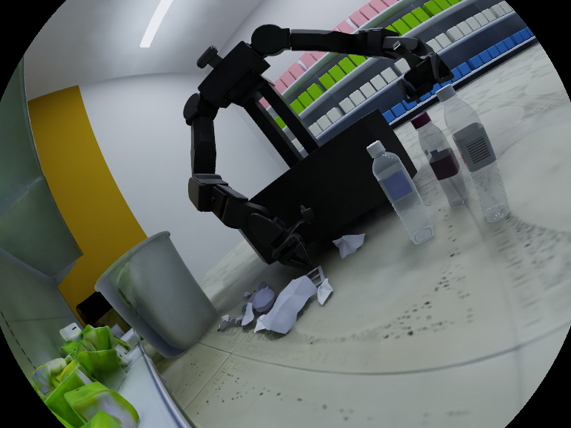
depth reading for the green packet at pixel [108, 362] (metres): 0.231
the clear bottle at pixel [431, 148] camera range (metres): 0.297
sensor-to-grey bin at pixel [154, 306] distance (metres): 0.506
farther one between the spot at [149, 351] and the spot at [297, 46]: spot at [149, 351]
